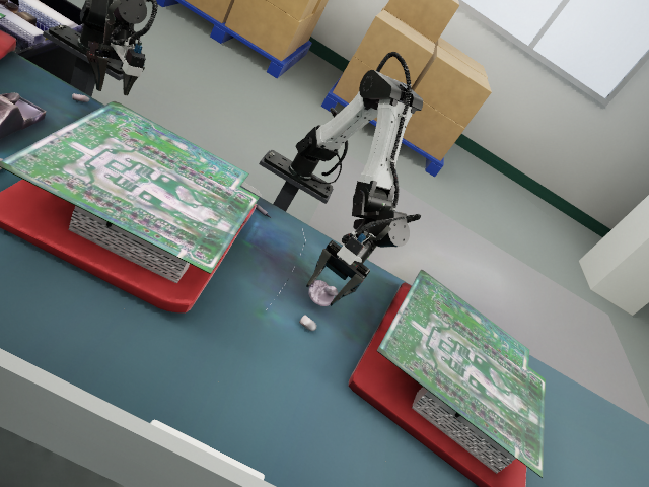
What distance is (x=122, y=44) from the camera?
1128mm

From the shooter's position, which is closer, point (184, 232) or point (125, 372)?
point (125, 372)

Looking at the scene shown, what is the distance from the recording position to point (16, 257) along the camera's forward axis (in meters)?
0.797

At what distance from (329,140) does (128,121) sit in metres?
0.461

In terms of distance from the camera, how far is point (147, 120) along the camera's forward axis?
1.087 m

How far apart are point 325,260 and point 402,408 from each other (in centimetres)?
31.9

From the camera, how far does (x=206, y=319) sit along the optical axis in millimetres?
886

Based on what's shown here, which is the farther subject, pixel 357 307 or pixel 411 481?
pixel 357 307

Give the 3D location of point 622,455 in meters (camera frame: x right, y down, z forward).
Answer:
(0.717, 0.509, 1.194)

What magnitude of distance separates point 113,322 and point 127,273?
8.9cm

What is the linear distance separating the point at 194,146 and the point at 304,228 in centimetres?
32.0

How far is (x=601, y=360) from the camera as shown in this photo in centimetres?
211.0

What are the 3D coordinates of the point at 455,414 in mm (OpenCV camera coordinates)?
(233, 302, 890)

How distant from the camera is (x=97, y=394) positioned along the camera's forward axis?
70.0 centimetres

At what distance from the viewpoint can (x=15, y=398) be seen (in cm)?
58.1

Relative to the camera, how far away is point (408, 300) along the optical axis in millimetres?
1061

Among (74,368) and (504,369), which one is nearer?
(74,368)
